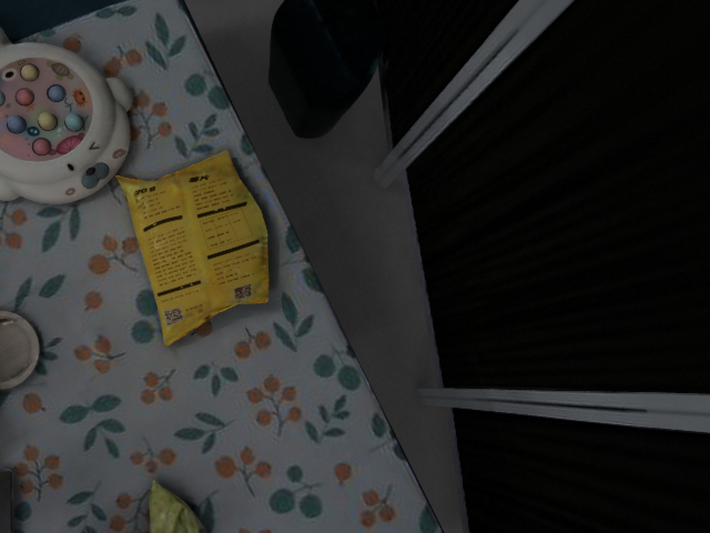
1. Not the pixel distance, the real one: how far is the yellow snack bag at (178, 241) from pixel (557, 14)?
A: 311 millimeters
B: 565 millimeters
B
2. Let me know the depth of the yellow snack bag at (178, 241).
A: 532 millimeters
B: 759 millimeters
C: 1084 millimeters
C
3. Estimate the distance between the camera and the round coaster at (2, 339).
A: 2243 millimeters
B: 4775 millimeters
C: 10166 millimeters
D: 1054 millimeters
D
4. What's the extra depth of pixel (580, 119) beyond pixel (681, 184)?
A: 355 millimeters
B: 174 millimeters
B
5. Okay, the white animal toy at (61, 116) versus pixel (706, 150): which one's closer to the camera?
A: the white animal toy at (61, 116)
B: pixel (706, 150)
B
